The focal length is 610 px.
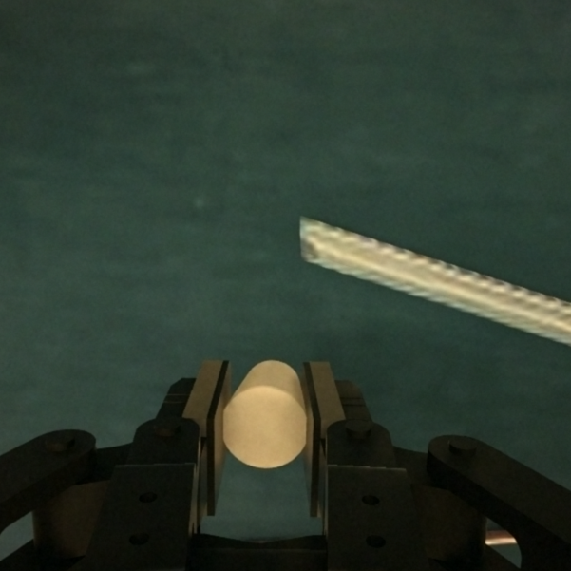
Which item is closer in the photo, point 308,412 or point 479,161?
point 308,412

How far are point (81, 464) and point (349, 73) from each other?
15.7 centimetres

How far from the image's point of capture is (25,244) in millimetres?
209

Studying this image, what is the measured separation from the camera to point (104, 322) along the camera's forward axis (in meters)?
0.212

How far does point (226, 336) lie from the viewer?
21.4 cm

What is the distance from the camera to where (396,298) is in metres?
0.215

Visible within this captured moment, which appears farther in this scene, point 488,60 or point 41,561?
point 488,60

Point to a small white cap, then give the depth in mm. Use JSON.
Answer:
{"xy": [259, 418], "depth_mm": 141}

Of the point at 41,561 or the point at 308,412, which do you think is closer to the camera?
the point at 41,561

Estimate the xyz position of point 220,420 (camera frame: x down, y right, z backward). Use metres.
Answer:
(0.030, -0.014, -0.135)

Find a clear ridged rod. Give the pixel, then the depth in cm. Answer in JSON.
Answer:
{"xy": [473, 292], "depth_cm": 20.1}

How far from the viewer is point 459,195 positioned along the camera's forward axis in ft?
0.698

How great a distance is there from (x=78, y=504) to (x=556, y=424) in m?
0.178

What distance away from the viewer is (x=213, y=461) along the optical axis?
124 mm

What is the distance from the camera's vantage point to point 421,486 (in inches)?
4.22

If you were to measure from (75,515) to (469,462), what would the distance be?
6.9 centimetres

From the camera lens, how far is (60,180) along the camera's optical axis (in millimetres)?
207

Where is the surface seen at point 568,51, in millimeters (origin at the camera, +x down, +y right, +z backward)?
(-81, 98, -210)

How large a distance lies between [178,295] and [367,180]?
77 millimetres
